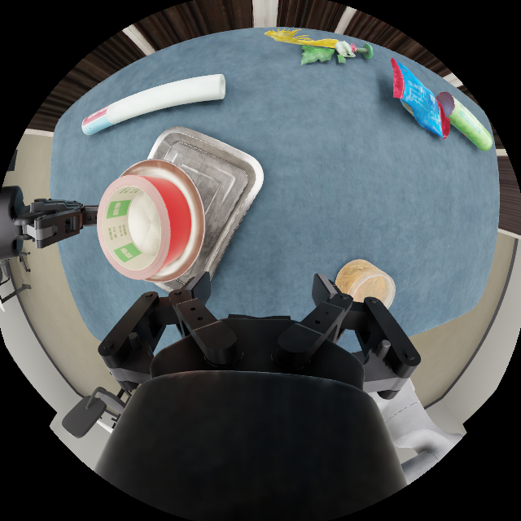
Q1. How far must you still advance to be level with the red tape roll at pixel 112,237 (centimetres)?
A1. 0.9 centimetres

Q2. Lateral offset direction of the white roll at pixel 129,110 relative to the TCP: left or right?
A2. left

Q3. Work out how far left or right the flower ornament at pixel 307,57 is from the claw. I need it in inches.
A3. right 3.0 inches

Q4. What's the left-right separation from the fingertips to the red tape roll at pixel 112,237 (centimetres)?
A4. left 16.1 centimetres

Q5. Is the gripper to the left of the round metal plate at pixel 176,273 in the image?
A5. no

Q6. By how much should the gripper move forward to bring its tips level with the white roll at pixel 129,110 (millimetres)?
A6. 98 millimetres

